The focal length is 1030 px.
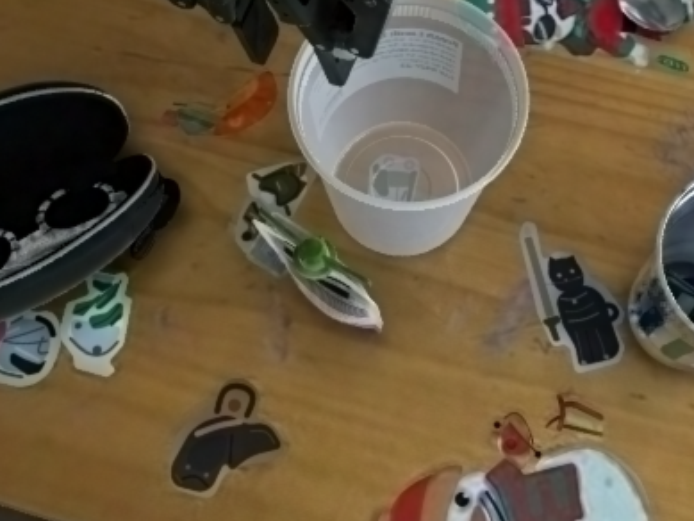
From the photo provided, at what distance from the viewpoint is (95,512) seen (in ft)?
1.910

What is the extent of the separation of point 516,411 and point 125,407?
0.226 meters

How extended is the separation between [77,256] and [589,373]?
298mm

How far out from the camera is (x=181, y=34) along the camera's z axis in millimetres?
661

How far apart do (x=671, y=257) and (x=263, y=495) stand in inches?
10.81

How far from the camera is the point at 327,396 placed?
59.6 cm

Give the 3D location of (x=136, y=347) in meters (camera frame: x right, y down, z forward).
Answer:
(-0.124, 0.051, 0.607)

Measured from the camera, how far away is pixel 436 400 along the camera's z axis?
1.948 ft

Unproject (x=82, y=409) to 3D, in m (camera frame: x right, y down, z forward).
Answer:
(-0.153, 0.086, 0.598)

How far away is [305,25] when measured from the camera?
0.435 m

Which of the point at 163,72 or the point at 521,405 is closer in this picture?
the point at 521,405

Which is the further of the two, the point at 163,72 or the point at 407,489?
the point at 163,72

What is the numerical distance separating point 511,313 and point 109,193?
25.0 cm

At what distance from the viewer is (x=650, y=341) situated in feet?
1.870

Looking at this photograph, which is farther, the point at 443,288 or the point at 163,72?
the point at 163,72

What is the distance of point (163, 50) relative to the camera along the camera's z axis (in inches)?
25.92

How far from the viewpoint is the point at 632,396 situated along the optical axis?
59.1 centimetres
